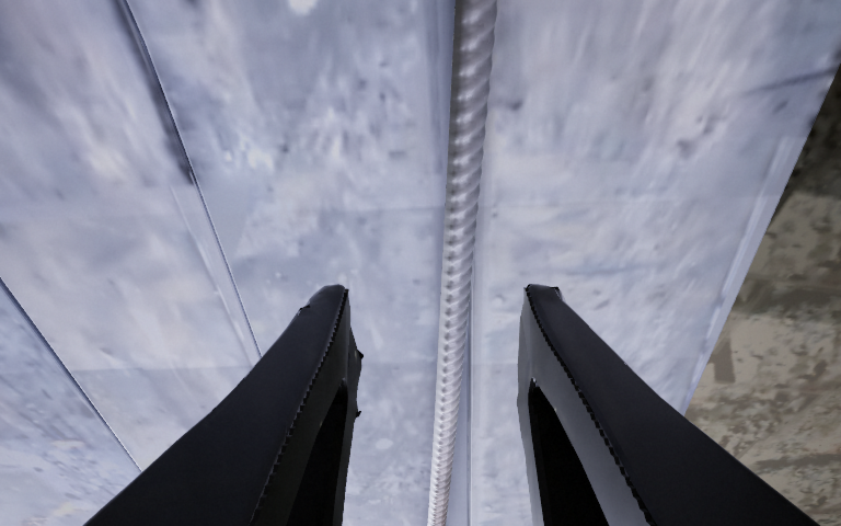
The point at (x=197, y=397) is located 25.7 cm from the end effector's fingertips.
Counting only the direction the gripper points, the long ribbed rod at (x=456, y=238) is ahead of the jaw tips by 10.6 cm.
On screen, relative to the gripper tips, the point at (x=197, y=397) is lower.
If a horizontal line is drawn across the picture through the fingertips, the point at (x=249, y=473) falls below it.
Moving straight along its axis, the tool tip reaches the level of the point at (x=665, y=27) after 11.5 cm.
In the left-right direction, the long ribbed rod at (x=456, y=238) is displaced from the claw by 1.1 cm right.
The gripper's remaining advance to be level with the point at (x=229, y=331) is 12.1 cm.
